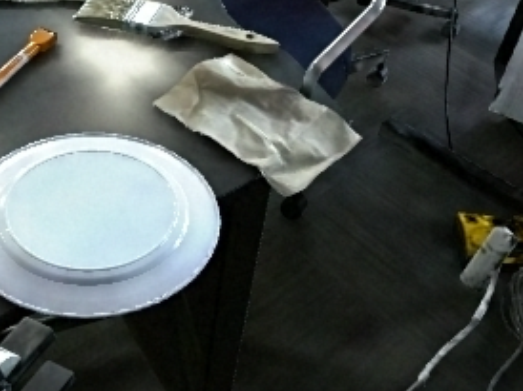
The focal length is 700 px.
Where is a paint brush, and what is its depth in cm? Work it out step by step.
Location: (121, 12)
Edge pixels: (82, 5), (278, 43)
Span in pixels = sqrt((278 - 82)**2 + (43 - 5)**2) = 200 px
Real span ~ 20.3 cm
Distance = focal length * real span / span in pixels = 700 * 20.3 / 200 = 71.0 cm
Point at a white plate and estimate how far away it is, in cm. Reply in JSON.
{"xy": [79, 227], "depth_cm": 50.3}
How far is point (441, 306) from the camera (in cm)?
142.7
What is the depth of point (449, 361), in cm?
133.4
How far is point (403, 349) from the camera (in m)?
1.340
